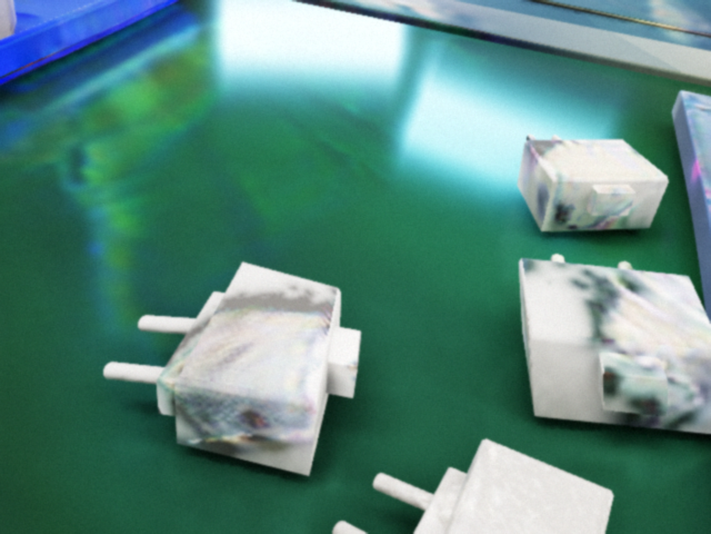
> The spot at <230, 57> vs the white housing @ <253, 365>: how much deeper into the scene is the first, in cm? A rough figure will do. Say it as you would aloud.
Twenty-two centimetres
> Quick one: the spot at <402, 463> or the spot at <433, 282>, which is farther out from the camera?
The spot at <433, 282>
> Can you estimate how far the spot at <206, 134> is from the white housing @ <253, 365>, in cm? A rough figure will do. Say it as you would aloud.
Seventeen centimetres
> Say the depth of the spot at <222, 204>. Use cm. A rough figure will do. Say it as you would aloud.
Twenty-eight centimetres
